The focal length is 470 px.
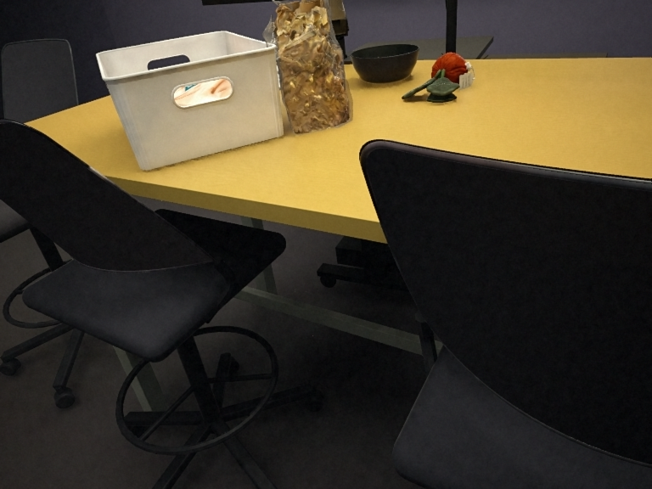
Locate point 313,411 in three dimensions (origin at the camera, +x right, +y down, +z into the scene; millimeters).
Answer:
(-41, 555, 1554)

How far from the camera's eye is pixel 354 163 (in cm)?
73.3

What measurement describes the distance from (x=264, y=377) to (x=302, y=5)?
0.941m

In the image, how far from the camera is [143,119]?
761mm

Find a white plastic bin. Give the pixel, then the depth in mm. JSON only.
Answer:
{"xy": [244, 122], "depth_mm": 836}

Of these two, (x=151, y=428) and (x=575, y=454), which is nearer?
(x=575, y=454)

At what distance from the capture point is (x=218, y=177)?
0.749 m

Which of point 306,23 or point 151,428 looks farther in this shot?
point 151,428

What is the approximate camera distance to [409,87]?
110.0 centimetres

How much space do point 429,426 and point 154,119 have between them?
2.072 ft

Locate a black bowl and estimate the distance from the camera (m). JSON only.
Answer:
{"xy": [370, 63], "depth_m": 1.108}

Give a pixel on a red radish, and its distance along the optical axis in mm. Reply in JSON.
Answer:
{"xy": [446, 69], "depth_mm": 1022}

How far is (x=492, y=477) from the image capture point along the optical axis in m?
0.553

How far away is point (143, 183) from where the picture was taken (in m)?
0.772

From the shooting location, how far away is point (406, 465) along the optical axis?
0.593 meters

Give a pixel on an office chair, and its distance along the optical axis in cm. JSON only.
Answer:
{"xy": [175, 283], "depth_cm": 101.8}

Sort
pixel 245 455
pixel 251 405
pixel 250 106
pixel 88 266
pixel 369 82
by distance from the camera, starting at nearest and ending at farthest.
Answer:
pixel 250 106 → pixel 88 266 → pixel 369 82 → pixel 245 455 → pixel 251 405

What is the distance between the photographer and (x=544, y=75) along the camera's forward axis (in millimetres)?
1054

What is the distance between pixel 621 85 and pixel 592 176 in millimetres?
861

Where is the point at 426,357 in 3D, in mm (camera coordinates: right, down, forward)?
(159, 179, 737)

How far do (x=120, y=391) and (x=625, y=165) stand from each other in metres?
1.310
